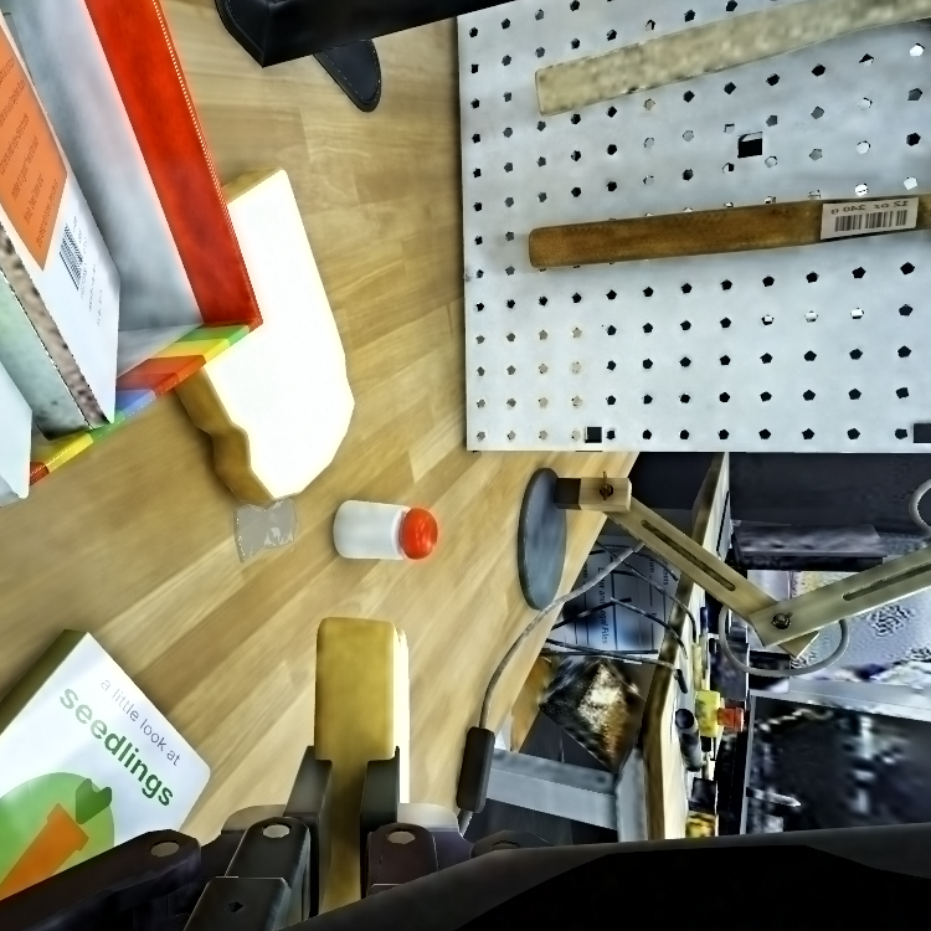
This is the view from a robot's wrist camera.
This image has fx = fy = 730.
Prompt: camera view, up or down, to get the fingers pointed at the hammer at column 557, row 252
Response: up

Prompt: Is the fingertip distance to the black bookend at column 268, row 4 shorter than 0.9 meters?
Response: yes

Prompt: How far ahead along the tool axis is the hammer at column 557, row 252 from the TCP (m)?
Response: 0.333

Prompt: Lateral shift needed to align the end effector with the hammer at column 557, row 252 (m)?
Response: right 0.121

